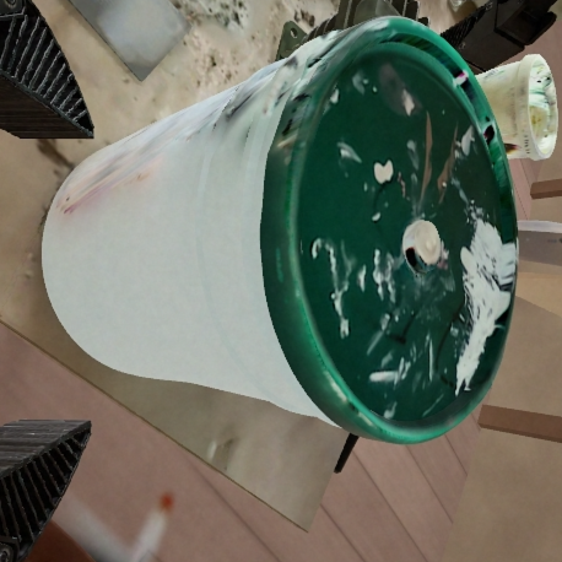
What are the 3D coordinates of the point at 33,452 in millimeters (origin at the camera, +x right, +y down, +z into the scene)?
(-66, 46, 142)

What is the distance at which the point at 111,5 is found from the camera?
376 millimetres

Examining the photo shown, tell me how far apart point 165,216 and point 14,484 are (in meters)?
0.133

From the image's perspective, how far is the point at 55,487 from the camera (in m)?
0.151

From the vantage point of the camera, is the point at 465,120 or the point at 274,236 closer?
the point at 274,236

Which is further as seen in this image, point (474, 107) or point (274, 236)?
point (474, 107)

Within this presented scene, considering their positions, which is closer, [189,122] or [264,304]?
[264,304]

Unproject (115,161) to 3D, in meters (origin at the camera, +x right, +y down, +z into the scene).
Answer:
(-0.093, -0.067, 0.300)

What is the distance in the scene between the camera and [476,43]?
0.326 m

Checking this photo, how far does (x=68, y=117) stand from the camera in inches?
6.17

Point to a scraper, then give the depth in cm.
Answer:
(149, 39), 39.8 cm

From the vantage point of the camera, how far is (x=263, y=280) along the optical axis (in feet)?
0.615

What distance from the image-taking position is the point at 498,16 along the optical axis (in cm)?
31.3

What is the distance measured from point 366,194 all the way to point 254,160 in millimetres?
47

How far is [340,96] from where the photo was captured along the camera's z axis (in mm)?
203

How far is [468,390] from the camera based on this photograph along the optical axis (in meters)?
0.266

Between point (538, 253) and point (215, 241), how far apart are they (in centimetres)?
29.7

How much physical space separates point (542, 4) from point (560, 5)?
46.7cm
